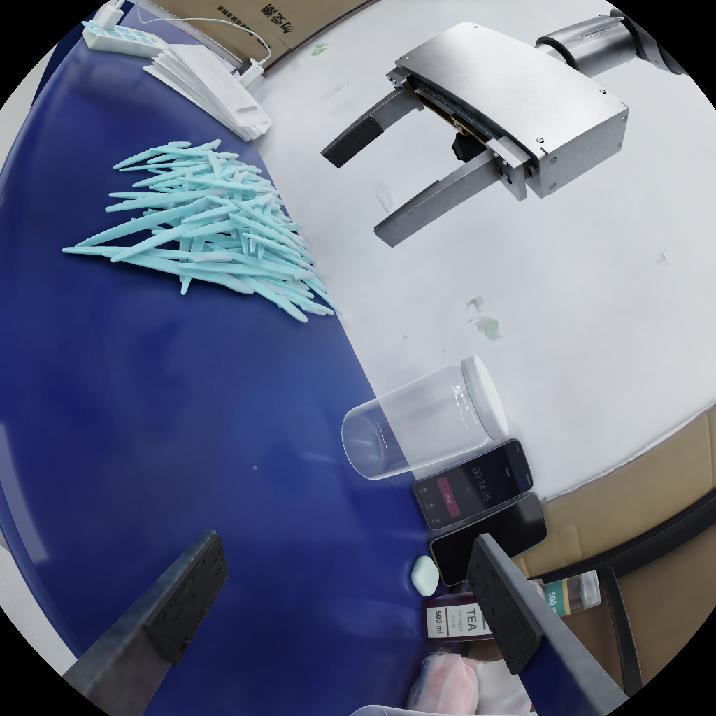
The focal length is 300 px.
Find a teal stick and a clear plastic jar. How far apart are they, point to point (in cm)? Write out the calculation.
Teal stick: pixel (201, 266), depth ≈ 21.7 cm
Clear plastic jar: pixel (426, 428), depth ≈ 24.4 cm
Offset across the image ≈ 23.0 cm
Depth offset = 24.4 − 21.7 = 2.7 cm
Straight-line distance = √(offset across the image² + depth offset²) = √(23.0² + 2.7²) = 23.2 cm
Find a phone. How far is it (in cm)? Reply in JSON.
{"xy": [473, 490], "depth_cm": 33.8}
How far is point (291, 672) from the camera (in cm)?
12.2
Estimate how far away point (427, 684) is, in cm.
16.6
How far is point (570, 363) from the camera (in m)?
0.303
